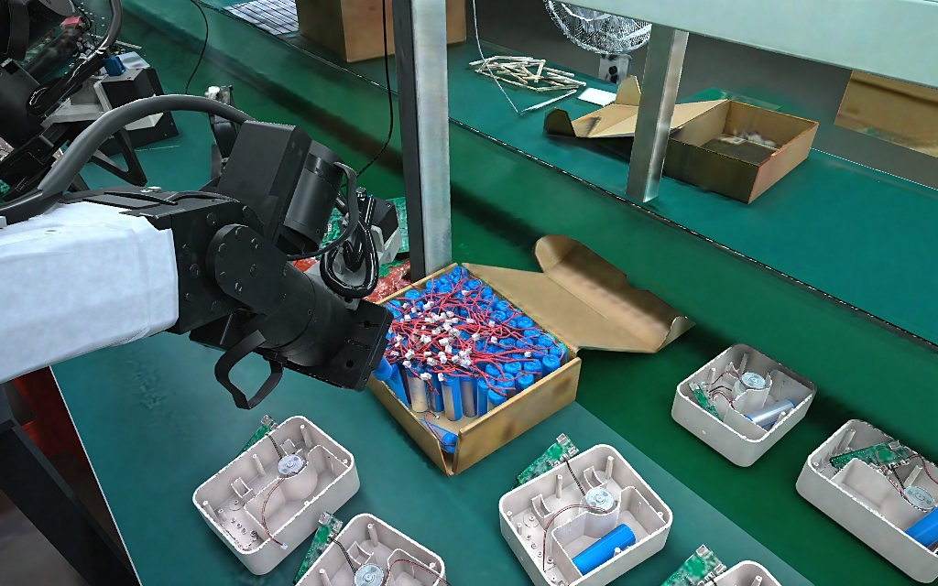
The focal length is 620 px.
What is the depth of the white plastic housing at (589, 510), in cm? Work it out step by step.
True size ≈ 13.1 cm
Edge pixels: (525, 570), (634, 470)
Apparent size = √((634 - 525)² + (570 - 470)²) = 148 px
Distance = focal length · true size / apparent size = 620 · 13.1 / 148 = 54.9 cm
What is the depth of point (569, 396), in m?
0.67
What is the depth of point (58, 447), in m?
1.43
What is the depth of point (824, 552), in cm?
54.9
